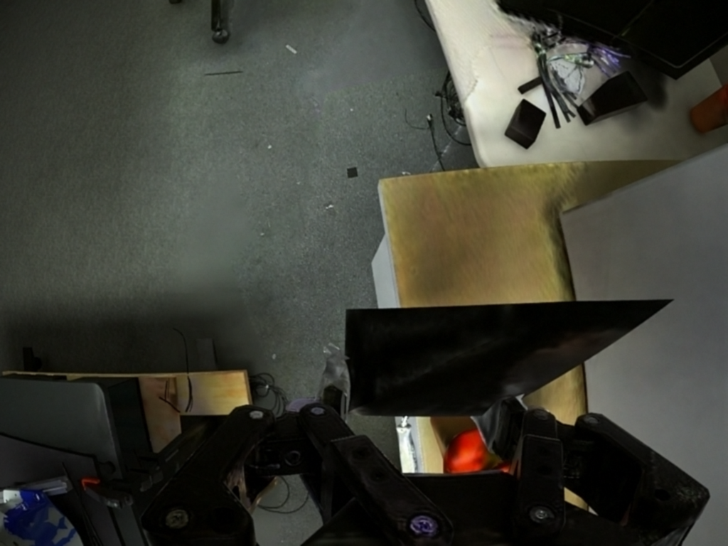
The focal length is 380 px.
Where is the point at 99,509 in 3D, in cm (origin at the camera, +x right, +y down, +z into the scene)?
(-46.8, 41.8, 45.9)

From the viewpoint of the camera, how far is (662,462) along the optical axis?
0.253 ft

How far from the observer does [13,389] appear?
0.475 meters

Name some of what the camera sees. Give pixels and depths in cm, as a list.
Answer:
- black angular block (522, 349): 10.3 cm
- small black box (598, 107): 49.6 cm

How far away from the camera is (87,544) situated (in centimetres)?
45.1

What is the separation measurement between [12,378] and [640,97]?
1276 millimetres

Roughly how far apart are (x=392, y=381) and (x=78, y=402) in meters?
0.631

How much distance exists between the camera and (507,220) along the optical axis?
1.145 ft

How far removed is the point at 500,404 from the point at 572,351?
0.137 feet

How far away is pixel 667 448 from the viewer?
0.600 ft

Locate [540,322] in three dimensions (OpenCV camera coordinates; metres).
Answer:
(0.048, 0.013, 0.094)

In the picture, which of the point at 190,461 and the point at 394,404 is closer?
the point at 190,461

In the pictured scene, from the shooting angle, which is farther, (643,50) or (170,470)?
(170,470)

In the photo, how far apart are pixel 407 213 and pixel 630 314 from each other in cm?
27.1

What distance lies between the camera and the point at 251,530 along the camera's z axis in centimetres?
6.0

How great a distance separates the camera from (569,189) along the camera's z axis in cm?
35.3

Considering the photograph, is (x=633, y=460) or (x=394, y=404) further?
(x=394, y=404)

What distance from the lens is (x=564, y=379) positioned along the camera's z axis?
34.1 centimetres
